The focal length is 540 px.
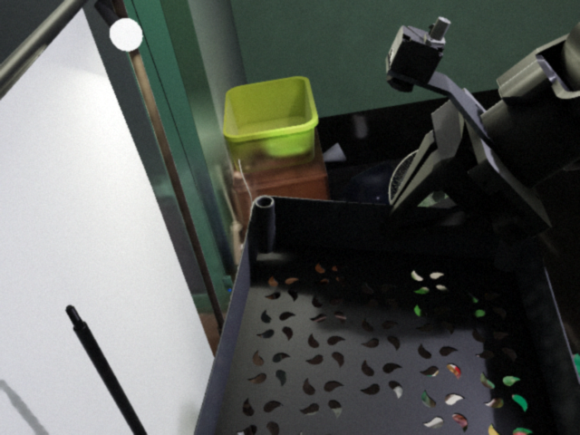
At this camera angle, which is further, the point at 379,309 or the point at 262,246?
the point at 262,246

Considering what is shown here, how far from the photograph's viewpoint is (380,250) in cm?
41.0

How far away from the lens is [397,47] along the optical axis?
309 millimetres

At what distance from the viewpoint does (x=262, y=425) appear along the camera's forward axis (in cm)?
30.1

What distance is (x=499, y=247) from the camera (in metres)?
0.385

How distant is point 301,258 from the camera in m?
0.406

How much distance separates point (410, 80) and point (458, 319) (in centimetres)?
15.9

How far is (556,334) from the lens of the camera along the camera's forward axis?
301mm

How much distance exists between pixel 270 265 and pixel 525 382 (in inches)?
7.27

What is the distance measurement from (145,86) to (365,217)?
74.8 centimetres

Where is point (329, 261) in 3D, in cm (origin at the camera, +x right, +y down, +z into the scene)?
(2.9, 3.3, 40.3)

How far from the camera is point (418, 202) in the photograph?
14.31 inches

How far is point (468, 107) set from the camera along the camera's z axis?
1.076 feet

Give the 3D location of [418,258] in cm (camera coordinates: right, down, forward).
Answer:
(9.6, 3.1, 40.3)

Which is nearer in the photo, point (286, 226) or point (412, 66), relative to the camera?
point (412, 66)

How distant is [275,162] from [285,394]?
71.21 inches
